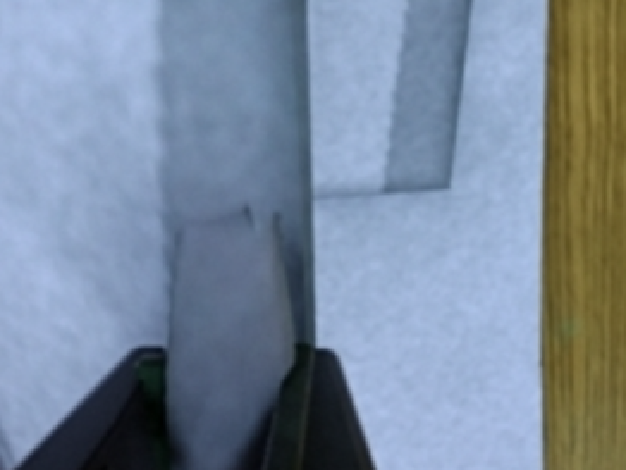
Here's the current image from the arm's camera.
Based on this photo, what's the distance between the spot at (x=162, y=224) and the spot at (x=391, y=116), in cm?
They're about 11.1cm apart.

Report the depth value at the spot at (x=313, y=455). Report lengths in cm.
It's about 6.4cm away.

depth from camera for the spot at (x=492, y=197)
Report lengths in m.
0.206m.

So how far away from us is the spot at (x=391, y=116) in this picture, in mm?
The spot at (x=391, y=116) sits about 187mm away.

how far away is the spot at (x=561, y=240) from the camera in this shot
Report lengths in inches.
About 8.9in from the camera.

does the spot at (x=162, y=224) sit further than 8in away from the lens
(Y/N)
N.

